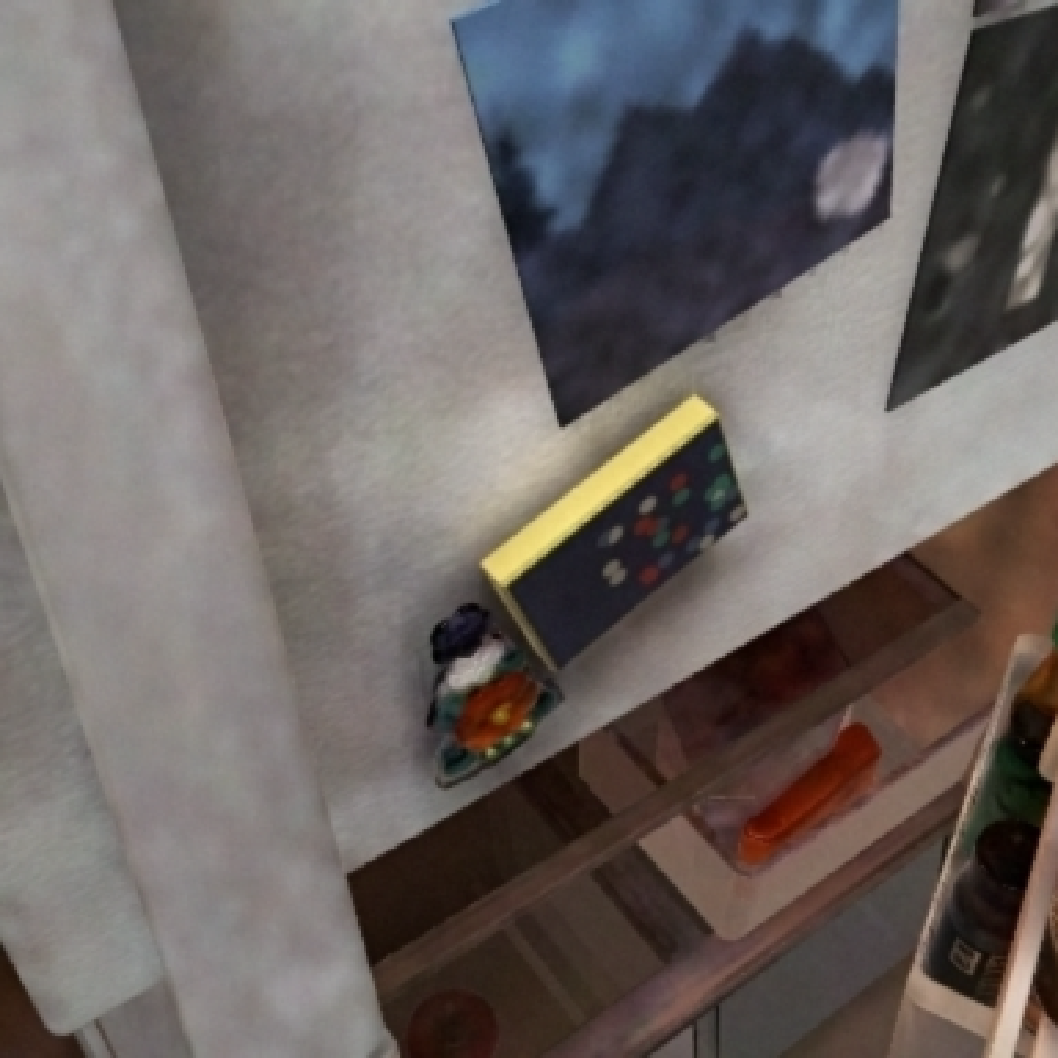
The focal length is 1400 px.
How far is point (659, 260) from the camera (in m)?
0.251
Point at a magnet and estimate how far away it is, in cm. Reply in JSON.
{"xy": [505, 712], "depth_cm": 28.1}
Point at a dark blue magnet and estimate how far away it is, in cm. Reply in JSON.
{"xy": [566, 585], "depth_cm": 27.5}
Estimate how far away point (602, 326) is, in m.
0.251
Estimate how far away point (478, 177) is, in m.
0.214
